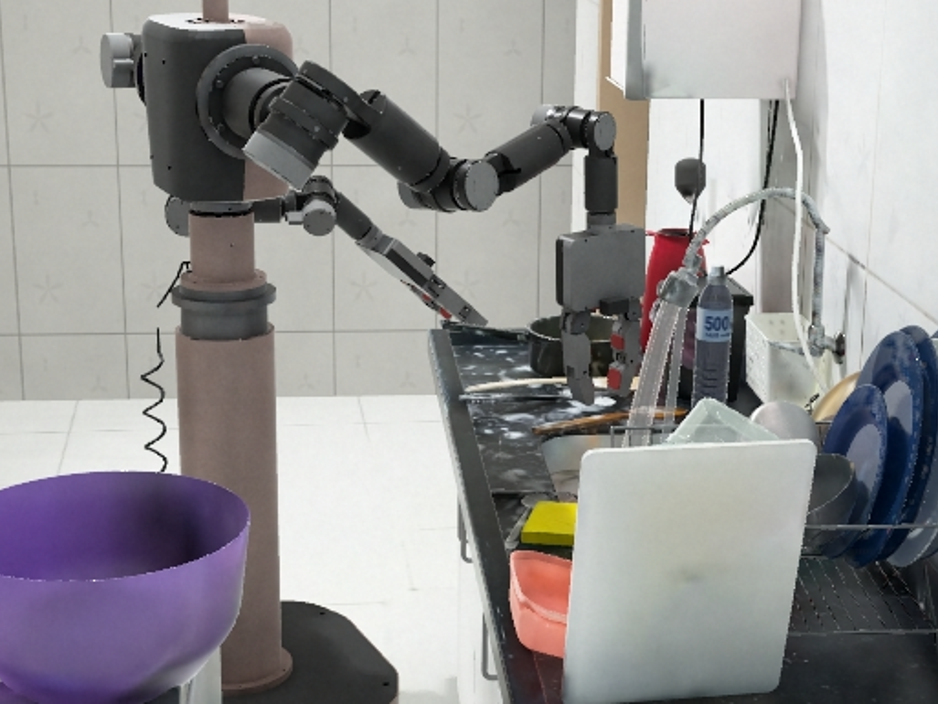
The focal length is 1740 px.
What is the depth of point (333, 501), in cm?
441.2
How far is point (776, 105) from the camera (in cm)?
269.3
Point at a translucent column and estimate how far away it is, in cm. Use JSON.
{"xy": [671, 308], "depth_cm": 235.3}
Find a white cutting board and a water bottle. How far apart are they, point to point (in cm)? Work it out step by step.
White cutting board: at (635, 624), depth ≈ 173.3 cm
Water bottle: at (715, 297), depth ≈ 263.0 cm
Offset in the image plane ≈ 39.0 cm
Depth offset = 263.0 − 173.3 = 89.7 cm
Straight-line distance = √(offset in the image plane² + depth offset²) = √(39.0² + 89.7²) = 97.8 cm
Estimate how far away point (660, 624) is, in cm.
173.9
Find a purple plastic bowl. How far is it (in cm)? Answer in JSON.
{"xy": [152, 584], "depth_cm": 158.8}
